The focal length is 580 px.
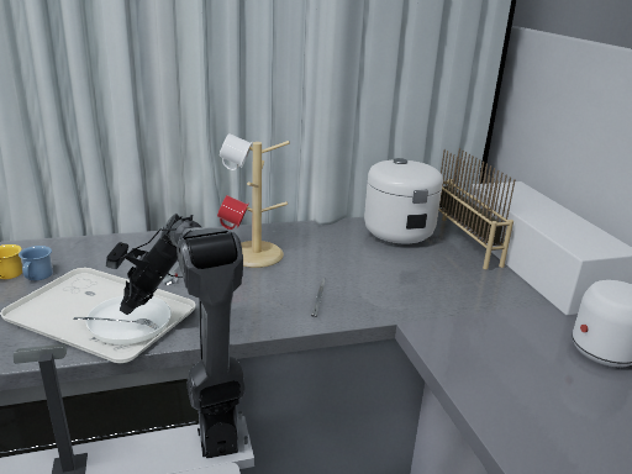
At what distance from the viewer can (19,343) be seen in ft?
4.026

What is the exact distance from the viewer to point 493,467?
1.008m

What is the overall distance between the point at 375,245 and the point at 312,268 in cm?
24.8

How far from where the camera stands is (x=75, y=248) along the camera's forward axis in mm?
1626

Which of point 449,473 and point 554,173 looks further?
point 554,173

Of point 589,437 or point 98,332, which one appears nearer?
point 589,437

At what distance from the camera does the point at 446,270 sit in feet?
5.291

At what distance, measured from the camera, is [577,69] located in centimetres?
163.7

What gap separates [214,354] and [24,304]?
2.035 feet

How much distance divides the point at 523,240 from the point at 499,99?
654mm

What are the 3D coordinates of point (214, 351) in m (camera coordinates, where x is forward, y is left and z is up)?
(0.994, 0.173, -0.194)

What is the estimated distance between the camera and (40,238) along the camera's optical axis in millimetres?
1670

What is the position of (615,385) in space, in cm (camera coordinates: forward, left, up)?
(119.7, -61.3, -30.5)

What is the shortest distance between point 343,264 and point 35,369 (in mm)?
804

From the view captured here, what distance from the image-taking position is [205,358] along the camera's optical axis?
1029 millimetres

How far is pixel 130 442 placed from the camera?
1.120 m

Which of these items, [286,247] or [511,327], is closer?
[511,327]
